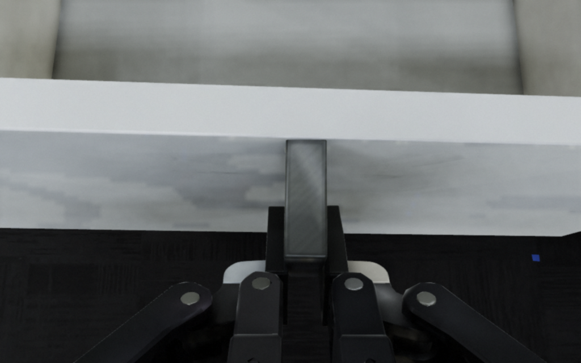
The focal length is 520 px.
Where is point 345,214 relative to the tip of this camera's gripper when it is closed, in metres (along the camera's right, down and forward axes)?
(0.022, -0.002, 0.062)

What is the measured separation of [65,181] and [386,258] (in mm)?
1449

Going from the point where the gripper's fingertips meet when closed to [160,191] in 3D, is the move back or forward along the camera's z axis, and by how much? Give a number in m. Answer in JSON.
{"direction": "forward", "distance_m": 0.021}

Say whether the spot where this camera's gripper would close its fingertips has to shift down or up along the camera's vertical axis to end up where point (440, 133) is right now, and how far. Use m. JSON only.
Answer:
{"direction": "up", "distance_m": 0.031}

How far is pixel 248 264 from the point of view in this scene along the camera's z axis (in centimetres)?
15.6

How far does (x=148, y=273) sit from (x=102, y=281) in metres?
0.131

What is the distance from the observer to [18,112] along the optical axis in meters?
0.140

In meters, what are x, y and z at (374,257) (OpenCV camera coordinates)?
(0.256, 0.230, 1.569)

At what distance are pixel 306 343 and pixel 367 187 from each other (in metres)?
1.372

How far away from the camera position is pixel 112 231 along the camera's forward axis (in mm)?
1534

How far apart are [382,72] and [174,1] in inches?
5.04

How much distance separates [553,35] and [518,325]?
147.6 cm

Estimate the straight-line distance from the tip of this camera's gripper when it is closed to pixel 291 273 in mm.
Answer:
16

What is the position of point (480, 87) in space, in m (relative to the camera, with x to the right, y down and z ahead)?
(0.110, -0.055, 0.300)

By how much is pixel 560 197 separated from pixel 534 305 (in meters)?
1.538

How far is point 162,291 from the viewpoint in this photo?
1.497m

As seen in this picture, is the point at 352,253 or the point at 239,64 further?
the point at 352,253

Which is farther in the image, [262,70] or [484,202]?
[262,70]

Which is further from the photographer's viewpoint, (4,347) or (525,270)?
(525,270)

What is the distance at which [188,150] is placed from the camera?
15.5cm

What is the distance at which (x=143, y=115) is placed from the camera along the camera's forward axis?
143 mm

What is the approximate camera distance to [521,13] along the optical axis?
306 mm

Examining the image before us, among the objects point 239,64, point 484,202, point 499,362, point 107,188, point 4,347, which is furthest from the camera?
point 4,347

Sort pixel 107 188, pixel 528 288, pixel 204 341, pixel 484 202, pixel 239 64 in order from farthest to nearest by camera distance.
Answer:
pixel 528 288 → pixel 239 64 → pixel 484 202 → pixel 107 188 → pixel 204 341

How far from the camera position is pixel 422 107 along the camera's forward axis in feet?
0.489

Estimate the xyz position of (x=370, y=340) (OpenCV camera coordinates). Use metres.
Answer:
(0.018, 0.036, 0.118)

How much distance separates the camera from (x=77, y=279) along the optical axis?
58.62 inches
